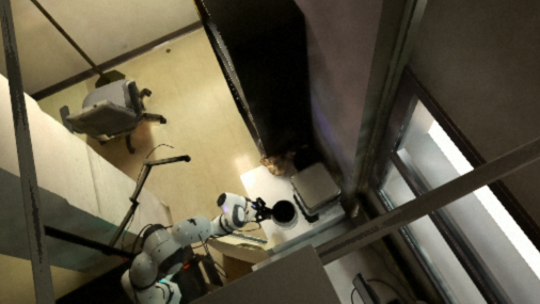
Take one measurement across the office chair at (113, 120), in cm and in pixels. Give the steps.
Physical size ≈ 66.7 cm
Opposite edges: (96, 88), (132, 154)
Size in pixels = √((132 − 96)² + (154 − 88)²) = 75 px
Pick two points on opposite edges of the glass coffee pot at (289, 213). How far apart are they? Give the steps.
Physical size ≈ 16.2 cm
Opposite edges: (275, 202), (289, 229)
Size in pixels = √((289 − 275)² + (229 − 202)²) = 30 px
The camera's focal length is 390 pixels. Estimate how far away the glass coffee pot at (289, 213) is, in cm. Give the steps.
Distance = focal length × physical size ÷ size in pixels = 390 × 16.2 ÷ 30 = 210.6 cm
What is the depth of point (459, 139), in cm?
103.5
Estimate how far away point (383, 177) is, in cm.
184.9
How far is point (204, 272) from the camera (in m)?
3.022
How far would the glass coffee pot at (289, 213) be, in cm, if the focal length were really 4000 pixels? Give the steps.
Distance = focal length × physical size ÷ size in pixels = 4000 × 16.2 ÷ 30 = 2160.0 cm
